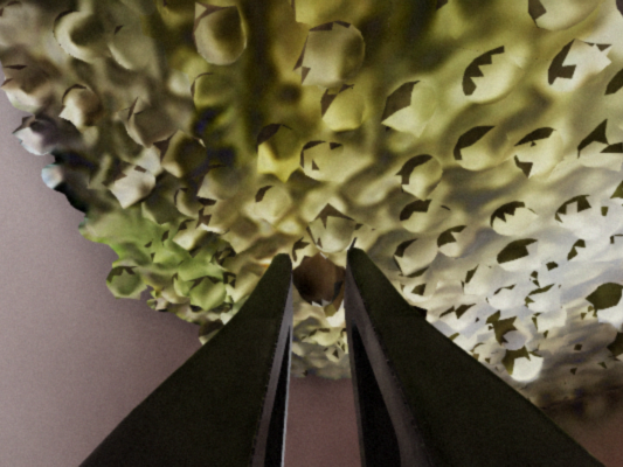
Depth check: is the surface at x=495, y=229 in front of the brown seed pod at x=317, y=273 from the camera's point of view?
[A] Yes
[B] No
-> [B]
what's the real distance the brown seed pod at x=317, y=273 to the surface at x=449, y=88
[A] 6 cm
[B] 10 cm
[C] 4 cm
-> [A]
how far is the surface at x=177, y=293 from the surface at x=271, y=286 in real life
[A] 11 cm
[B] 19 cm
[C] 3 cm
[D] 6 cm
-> [A]
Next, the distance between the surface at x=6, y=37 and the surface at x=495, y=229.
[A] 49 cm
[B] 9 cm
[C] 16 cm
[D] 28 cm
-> [C]
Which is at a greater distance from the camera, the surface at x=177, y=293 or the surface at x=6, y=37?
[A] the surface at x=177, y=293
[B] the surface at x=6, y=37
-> [A]
